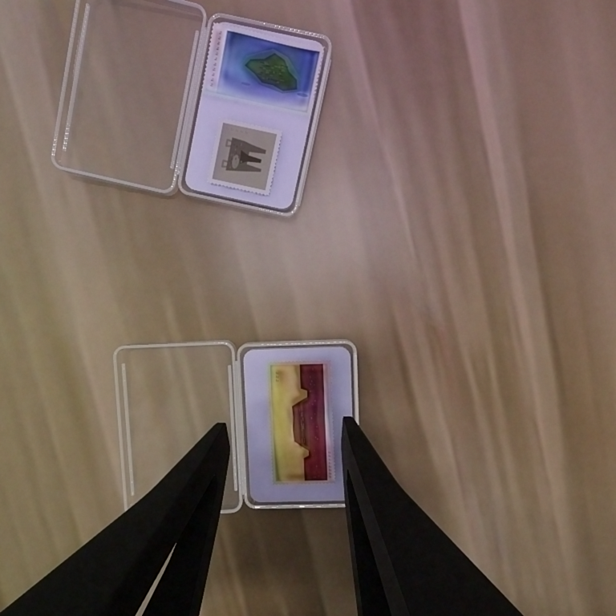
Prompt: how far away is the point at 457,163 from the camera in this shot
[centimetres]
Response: 14.3cm

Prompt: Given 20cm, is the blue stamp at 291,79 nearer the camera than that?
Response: yep

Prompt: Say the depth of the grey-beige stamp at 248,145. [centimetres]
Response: 13.8cm

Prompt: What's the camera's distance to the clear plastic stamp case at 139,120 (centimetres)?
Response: 14.3cm

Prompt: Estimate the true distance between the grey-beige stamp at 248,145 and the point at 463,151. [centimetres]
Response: 10.1cm

